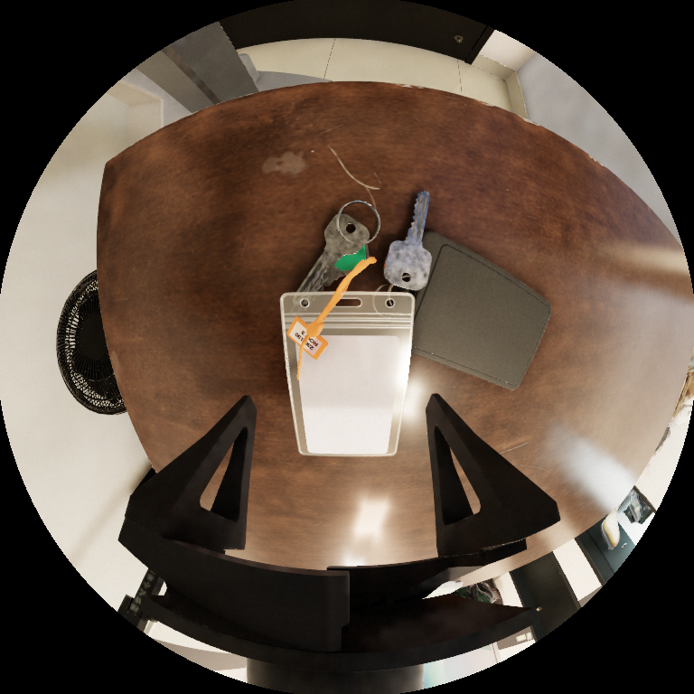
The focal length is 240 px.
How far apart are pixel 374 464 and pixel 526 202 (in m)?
0.206

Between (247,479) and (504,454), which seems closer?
(247,479)

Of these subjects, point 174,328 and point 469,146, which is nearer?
point 469,146

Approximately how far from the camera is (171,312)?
0.127m

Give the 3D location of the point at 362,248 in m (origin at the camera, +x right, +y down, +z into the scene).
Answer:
(0.008, -0.049, 0.113)

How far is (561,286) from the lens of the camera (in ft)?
0.387

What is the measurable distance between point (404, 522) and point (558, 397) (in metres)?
0.179

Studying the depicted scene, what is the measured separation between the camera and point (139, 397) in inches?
5.80

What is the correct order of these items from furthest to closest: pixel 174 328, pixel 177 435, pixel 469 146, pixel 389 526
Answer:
pixel 389 526 > pixel 177 435 > pixel 174 328 > pixel 469 146

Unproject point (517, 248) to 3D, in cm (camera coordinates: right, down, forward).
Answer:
(10.4, -6.0, 11.3)

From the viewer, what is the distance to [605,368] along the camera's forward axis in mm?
137

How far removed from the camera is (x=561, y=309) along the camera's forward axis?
123 mm

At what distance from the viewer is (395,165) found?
102 mm

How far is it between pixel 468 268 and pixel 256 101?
0.543 feet

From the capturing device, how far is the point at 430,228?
0.370 feet

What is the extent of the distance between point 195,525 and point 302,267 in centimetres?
12.4

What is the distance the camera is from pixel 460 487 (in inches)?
3.52
